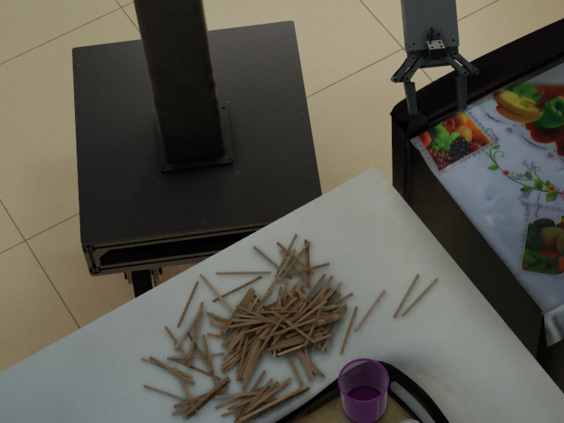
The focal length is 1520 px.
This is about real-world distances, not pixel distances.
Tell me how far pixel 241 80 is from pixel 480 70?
82.3cm

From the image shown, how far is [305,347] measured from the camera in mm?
2853

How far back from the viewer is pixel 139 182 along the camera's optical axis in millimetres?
3588

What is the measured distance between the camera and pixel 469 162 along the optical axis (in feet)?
9.829

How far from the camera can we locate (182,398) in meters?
2.813

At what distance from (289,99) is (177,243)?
44.4cm

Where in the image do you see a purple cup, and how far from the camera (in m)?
(360,388), 2.797 m

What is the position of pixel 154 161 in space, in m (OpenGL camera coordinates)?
(-0.303, 0.119, -3.622)

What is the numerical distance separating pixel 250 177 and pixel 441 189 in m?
0.702

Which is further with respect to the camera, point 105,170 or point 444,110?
point 105,170

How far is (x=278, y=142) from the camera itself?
11.919 ft

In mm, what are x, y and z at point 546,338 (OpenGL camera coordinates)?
(497, -238, -2834)

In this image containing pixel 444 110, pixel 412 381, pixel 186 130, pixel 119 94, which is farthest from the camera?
pixel 119 94

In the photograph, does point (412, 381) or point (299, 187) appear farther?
point (299, 187)

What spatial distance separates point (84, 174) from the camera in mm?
3614

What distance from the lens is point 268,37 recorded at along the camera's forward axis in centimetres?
382.8

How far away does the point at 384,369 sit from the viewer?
8.889ft

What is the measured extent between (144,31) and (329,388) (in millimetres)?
913
